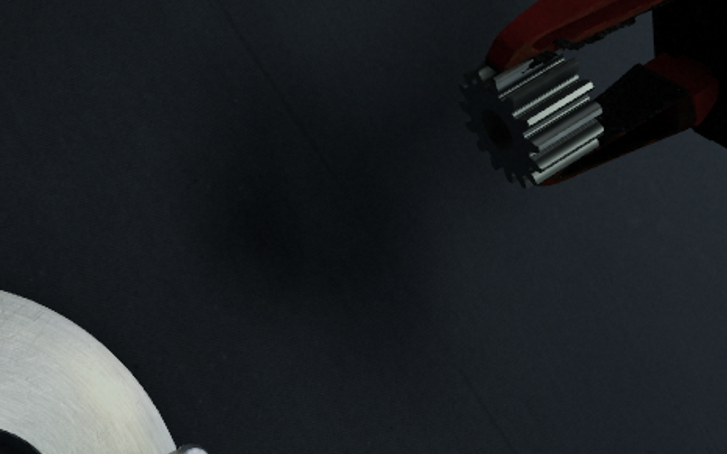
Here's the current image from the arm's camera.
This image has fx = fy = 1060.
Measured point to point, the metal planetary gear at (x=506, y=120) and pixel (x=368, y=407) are 5.4 inches apart.
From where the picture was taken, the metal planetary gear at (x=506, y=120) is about 13.1 inches away.
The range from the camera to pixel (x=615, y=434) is 20.8 inches.
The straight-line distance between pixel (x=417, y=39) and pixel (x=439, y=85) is 1.1 inches.
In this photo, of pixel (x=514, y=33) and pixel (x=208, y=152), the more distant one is pixel (x=208, y=152).
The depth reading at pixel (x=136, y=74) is 15.8 inches.
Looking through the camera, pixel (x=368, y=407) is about 16.2 inches away.
